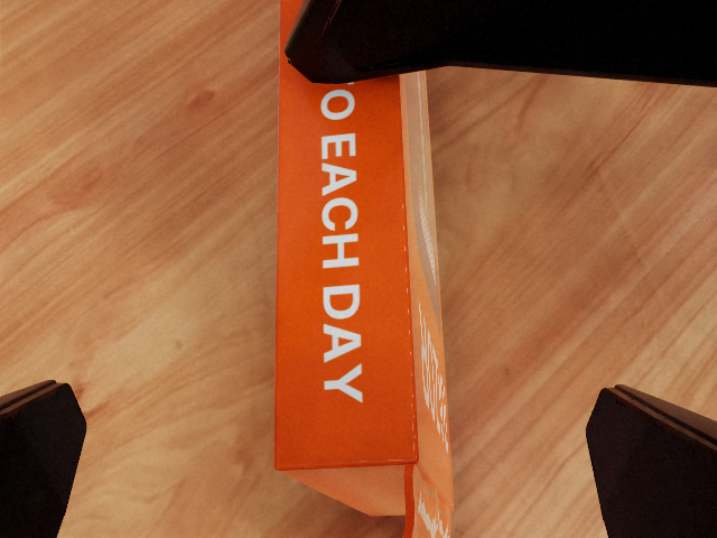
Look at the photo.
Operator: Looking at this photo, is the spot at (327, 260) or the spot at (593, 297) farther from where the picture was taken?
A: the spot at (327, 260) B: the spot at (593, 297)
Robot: B
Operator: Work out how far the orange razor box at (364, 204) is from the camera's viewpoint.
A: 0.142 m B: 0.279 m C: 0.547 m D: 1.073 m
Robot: A
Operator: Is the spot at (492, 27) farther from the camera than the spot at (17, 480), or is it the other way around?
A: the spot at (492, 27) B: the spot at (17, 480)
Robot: A
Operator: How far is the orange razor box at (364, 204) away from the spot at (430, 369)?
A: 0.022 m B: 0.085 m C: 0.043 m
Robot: C
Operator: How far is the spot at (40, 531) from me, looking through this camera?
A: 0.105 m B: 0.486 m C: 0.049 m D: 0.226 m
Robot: A
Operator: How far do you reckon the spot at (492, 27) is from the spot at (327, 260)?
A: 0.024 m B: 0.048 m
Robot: B
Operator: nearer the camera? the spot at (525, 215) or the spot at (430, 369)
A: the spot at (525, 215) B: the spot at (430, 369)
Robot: B
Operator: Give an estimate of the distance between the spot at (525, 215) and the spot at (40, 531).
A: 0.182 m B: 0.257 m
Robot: A
